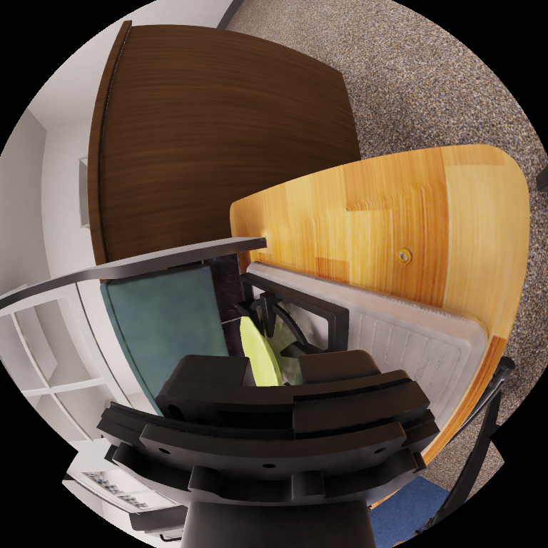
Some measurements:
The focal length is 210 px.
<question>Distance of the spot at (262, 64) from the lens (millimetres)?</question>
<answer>The spot at (262, 64) has a depth from the camera of 344 mm.</answer>
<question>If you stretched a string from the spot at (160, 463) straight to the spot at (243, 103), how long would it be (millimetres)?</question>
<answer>The spot at (160, 463) and the spot at (243, 103) sit about 545 mm from each other.</answer>
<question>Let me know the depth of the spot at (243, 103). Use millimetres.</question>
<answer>The camera sees the spot at (243, 103) at a depth of 354 mm.</answer>
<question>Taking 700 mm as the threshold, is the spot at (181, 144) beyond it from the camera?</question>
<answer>no</answer>
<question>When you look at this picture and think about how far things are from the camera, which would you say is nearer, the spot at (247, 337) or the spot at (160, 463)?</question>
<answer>Checking the spot at (247, 337) against the spot at (160, 463), the one with less depth is the spot at (160, 463).</answer>
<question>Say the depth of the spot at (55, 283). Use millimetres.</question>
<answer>The range from the camera to the spot at (55, 283) is 132 mm.</answer>
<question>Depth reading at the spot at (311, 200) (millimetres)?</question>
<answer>From the viewpoint of this photo, the spot at (311, 200) is 133 mm away.</answer>
